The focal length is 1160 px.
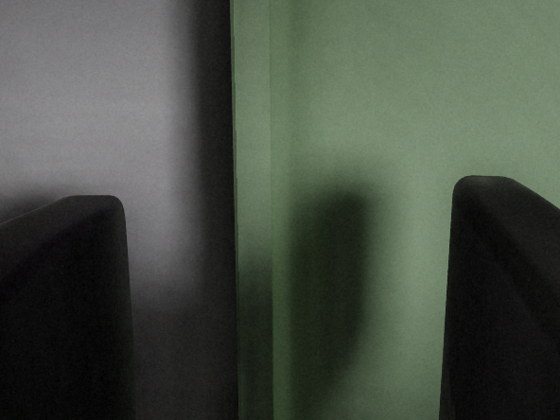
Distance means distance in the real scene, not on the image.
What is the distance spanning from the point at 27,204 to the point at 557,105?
5.8 centimetres

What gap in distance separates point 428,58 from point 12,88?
4.2 cm

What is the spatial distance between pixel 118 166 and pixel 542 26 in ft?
0.155

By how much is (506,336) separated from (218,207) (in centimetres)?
5.9

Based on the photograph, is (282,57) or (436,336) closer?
(282,57)

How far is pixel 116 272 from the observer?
9.5cm

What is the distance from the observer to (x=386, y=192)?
125 mm

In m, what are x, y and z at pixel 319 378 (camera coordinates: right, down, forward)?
(0.004, 0.019, 0.131)

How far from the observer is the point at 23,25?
0.114 m

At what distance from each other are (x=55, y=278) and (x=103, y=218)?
11 millimetres

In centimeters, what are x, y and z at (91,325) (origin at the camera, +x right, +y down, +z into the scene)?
(-1.4, 0.9, 8.8)

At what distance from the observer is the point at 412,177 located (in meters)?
0.125

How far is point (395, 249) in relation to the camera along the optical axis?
0.420 ft

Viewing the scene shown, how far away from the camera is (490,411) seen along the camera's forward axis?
0.248 feet

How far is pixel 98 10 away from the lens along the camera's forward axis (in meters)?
0.115

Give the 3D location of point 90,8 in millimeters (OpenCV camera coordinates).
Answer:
(-19, -20, 115)

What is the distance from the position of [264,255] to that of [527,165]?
0.035 m

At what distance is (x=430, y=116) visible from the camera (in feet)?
0.404

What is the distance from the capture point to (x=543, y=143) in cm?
12.7
